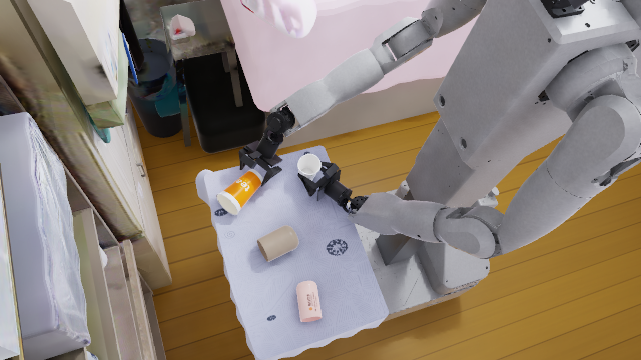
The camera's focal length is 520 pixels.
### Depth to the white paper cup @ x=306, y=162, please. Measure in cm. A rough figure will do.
The distance between the lens and the white paper cup @ x=306, y=162 is 167 centimetres.

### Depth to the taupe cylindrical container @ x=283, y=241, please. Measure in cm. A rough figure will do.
The distance between the lens and the taupe cylindrical container @ x=283, y=241 is 152 centimetres.

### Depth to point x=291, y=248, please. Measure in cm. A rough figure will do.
The distance between the lens and point x=291, y=248 is 154 centimetres.

